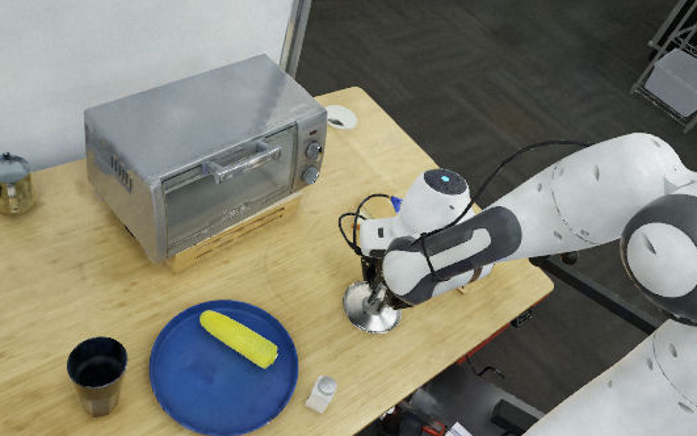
depth at the wooden stand at column 273, row 212: 1214 mm
sensor-to-small steel pitcher at column 16, row 185 distance: 1047 mm
viewer distance to the white shaker at column 318, row 402: 987 mm
depth of the grey toaster oven at column 159, row 189: 927 mm
viewer distance to the yellow corn cob at column 253, row 351: 1007 mm
